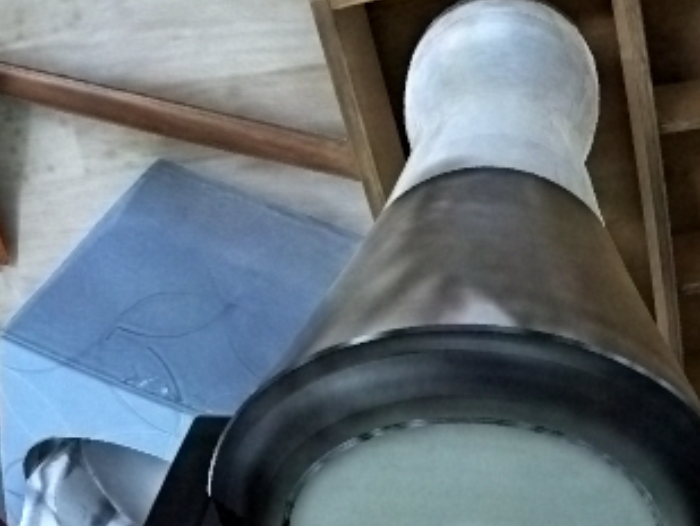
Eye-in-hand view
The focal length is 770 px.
1. Camera-to-spot at (75, 404) range?
[A] 22.5 centimeters [B] 14.8 centimeters
A
2. the spot at (664, 80) vs the spot at (519, 474), which is further away
[A] the spot at (664, 80) [B] the spot at (519, 474)
A
3. Say which is more distant from the camera: the spot at (282, 277) or the spot at (506, 325).
[A] the spot at (506, 325) [B] the spot at (282, 277)
B
4. Depth of the spot at (356, 69) from the viewer?
[A] 35.1 centimeters [B] 49.3 centimeters [C] 24.9 centimeters
C
5. What's the distance between the spot at (282, 277) and the spot at (519, 474)?
[A] 21.0 centimeters [B] 44.6 centimeters
A
6. Where along the depth axis is the spot at (368, 23), counting from the camera?
[A] 46.2 centimeters [B] 27.3 centimeters
B
